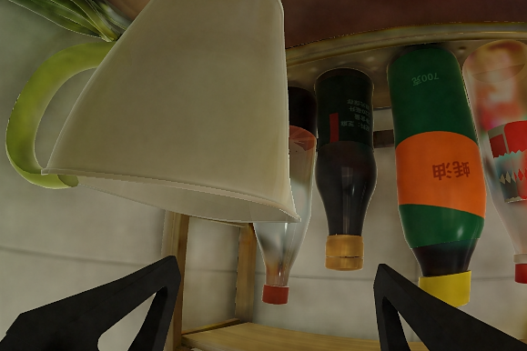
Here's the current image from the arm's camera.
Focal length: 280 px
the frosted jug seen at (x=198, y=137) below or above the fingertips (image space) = above
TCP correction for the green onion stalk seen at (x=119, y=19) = 0.14 metres to the left / 0.14 metres up
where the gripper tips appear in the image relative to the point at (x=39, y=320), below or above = above
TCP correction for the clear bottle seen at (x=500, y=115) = 0.18 metres to the right / 0.06 metres up
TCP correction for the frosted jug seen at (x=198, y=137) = 0.03 metres to the left / 0.06 metres up
